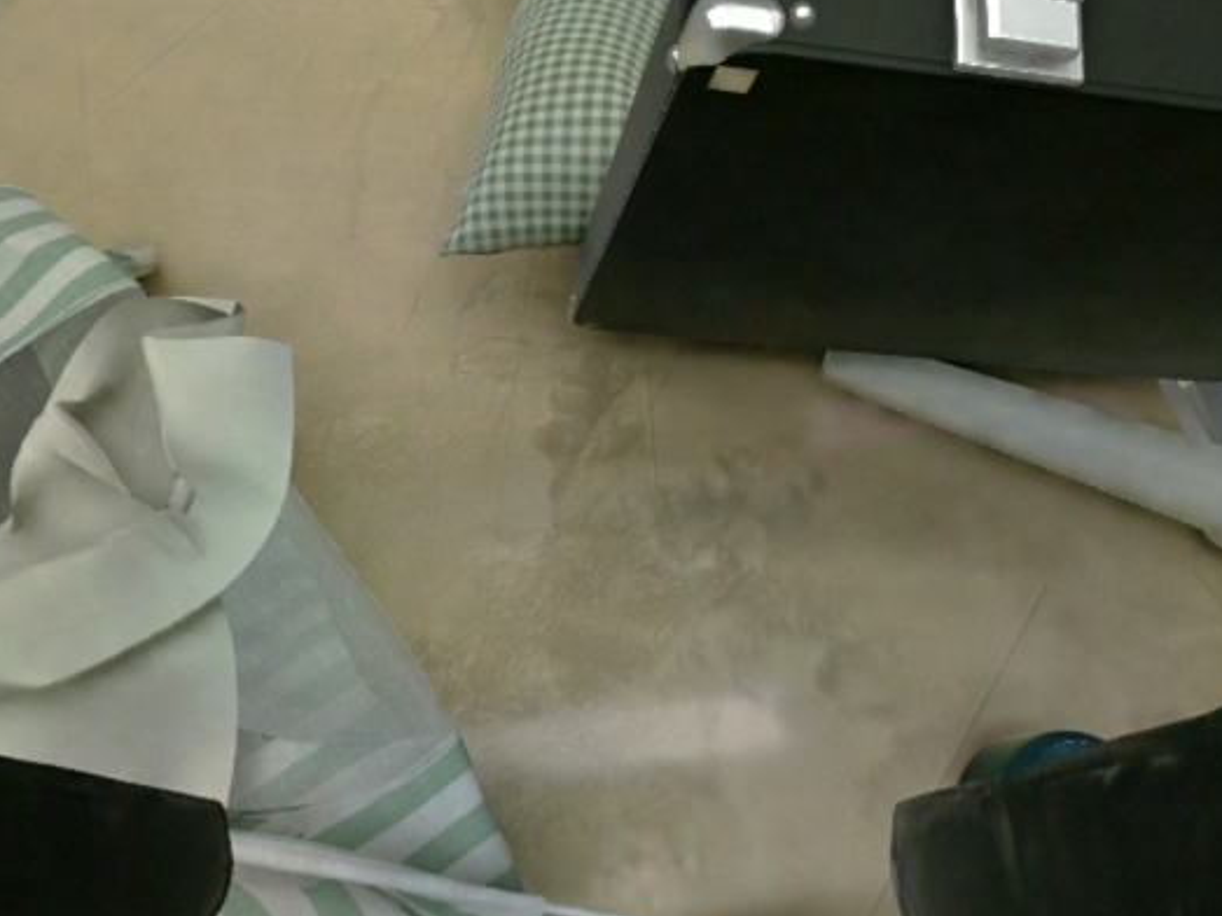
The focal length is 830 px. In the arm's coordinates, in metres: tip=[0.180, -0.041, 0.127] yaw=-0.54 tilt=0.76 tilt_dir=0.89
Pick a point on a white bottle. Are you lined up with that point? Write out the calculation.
White bottle: pixel (1068, 438)
Spot straight below the gripper: (509, 853)
Error right in the image ≈ 0.221 m
Error up in the image ≈ 0.151 m
Image right, in the arm's axes = (cos(yaw), sin(yaw)) = (cos(-0.54), sin(-0.54)) = (0.858, -0.514)
Image up, in the arm's axes = (-sin(yaw), cos(yaw)) = (0.514, 0.858)
Move = error right · image right + error up · image up = 0.221 · (0.858, -0.514) + 0.151 · (0.514, 0.858) = (0.267, 0.016) m
New position = tip + move = (0.180, -0.041) + (0.267, 0.016) = (0.447, -0.025) m
Length of the move = √(0.267² + 0.016²) = 0.267 m
Lined up (within 0.02 m)? 0.267 ≥ 0.02, so no
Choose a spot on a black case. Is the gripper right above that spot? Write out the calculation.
Black case: pixel (889, 185)
Spot straight below the gripper: (509, 853)
Error right in the image ≈ 0.072 m
Error up in the image ≈ 0.125 m
Image right, in the arm's axes = (cos(yaw), sin(yaw)) = (cos(-0.54), sin(-0.54)) = (0.858, -0.514)
Image up, in the arm's axes = (-sin(yaw), cos(yaw)) = (0.514, 0.858)
Move = error right · image right + error up · image up = 0.072 · (0.858, -0.514) + 0.125 · (0.514, 0.858) = (0.126, 0.070) m
New position = tip + move = (0.180, -0.041) + (0.126, 0.070) = (0.306, 0.029) m
Length of the move = √(0.126² + 0.070²) = 0.144 m
Lined up (within 0.02 m)? 0.144 ≥ 0.02, so no
